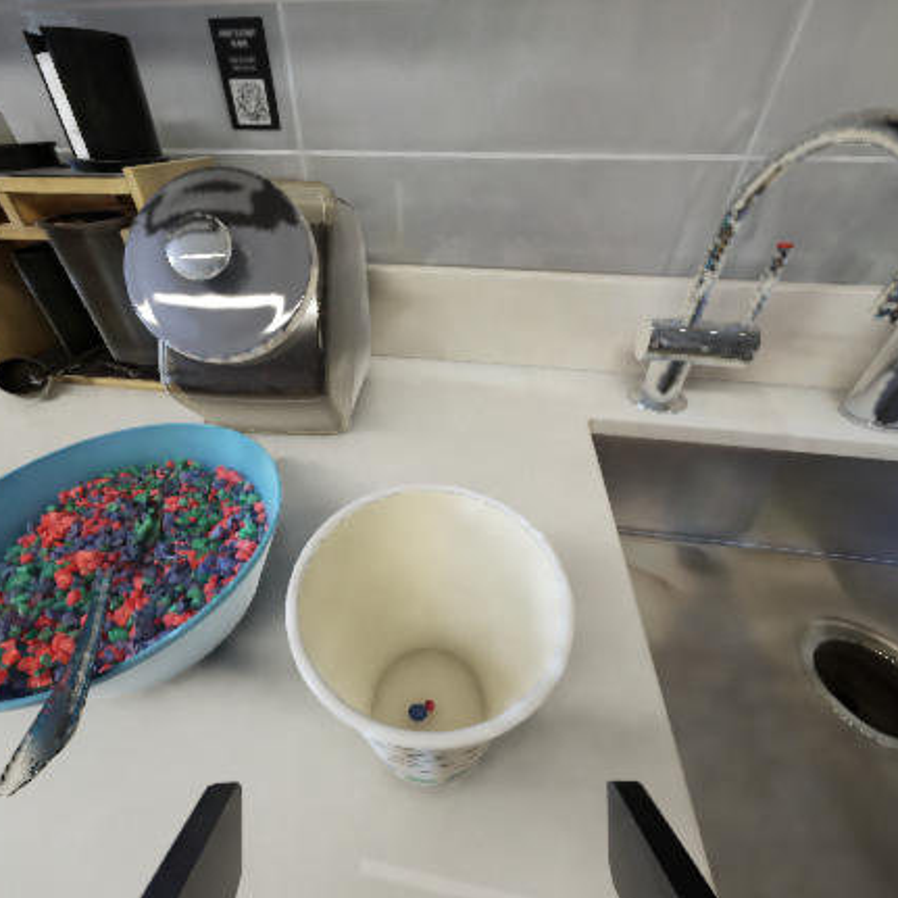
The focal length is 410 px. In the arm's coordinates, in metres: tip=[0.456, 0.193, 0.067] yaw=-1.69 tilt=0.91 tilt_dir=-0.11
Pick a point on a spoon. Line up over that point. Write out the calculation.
Spoon: at (38, 751)
Where the gripper would land: (424, 858)
Offset right in the image ≈ -0.113 m
Offset up in the image ≈ 0.013 m
Image right, in the arm's axes = (cos(yaw), sin(yaw)) = (cos(-1.69), sin(-1.69)) = (-0.119, -0.993)
Image up, in the arm's axes = (-sin(yaw), cos(yaw)) = (0.993, -0.119)
Move = offset right × image right + offset up × image up = -0.113 × (-0.119, -0.993) + 0.013 × (0.993, -0.119) = (0.026, 0.111) m
New position = tip + move = (0.456, 0.193) + (0.026, 0.111) = (0.482, 0.304) m
Distance to move = √(0.026² + 0.111²) = 0.114 m
Already lined up (within 0.02 m)? 0.114 ≥ 0.02, so no
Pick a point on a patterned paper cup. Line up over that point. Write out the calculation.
Patterned paper cup: at (434, 578)
Where the gripper would land: (424, 858)
Offset right in the image ≈ 0.004 m
Offset up in the image ≈ 0.085 m
Image right, in the arm's axes = (cos(yaw), sin(yaw)) = (cos(-1.69), sin(-1.69)) = (-0.119, -0.993)
Image up, in the arm's axes = (-sin(yaw), cos(yaw)) = (0.993, -0.119)
Move = offset right × image right + offset up × image up = 0.004 × (-0.119, -0.993) + 0.085 × (0.993, -0.119) = (0.084, -0.014) m
New position = tip + move = (0.456, 0.193) + (0.084, -0.014) = (0.540, 0.179) m
Distance to move = √(0.084² + (-0.014)²) = 0.085 m
Already lined up (within 0.02 m)? 0.085 ≥ 0.02, so no
